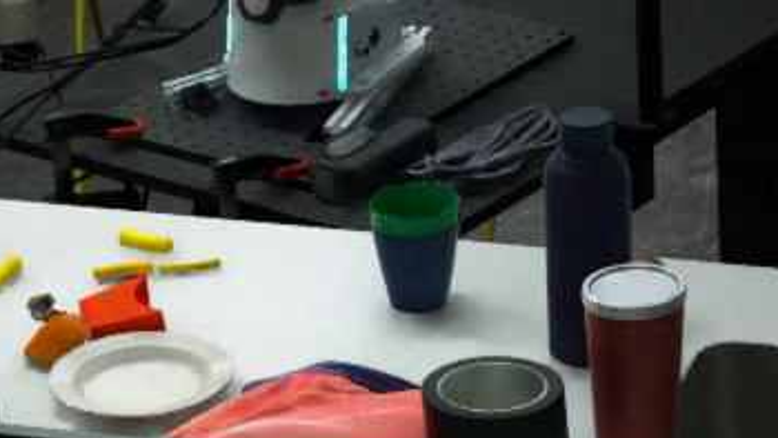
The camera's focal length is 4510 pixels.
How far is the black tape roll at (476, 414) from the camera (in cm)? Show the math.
Real size ≈ 11.2 cm
Edges: (424, 420), (566, 407)
Size in pixels = √((566 - 424)² + (420 - 407)²) = 143 px
Distance from the camera = focal length × real size / size in pixels = 4510 × 11.2 / 143 = 353.2 cm
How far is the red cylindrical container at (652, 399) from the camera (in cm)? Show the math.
Real size ≈ 7.1 cm
Edges: (591, 388), (680, 386)
Size in pixels = √((680 - 591)² + (388 - 386)²) = 89 px
Distance from the camera = focal length × real size / size in pixels = 4510 × 7.1 / 89 = 359.8 cm
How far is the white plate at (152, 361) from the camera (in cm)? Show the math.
Real size ≈ 15.8 cm
Edges: (48, 374), (233, 374)
Size in pixels = 233 - 48 = 185 px
Distance from the camera = focal length × real size / size in pixels = 4510 × 15.8 / 185 = 385.2 cm
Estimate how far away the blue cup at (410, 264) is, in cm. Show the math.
Real size ≈ 6.3 cm
Edges: (380, 266), (453, 262)
Size in pixels = √((453 - 380)² + (266 - 262)²) = 73 px
Distance from the camera = focal length × real size / size in pixels = 4510 × 6.3 / 73 = 389.2 cm
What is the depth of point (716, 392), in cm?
388.0
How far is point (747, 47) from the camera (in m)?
4.784
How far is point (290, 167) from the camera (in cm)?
451.5
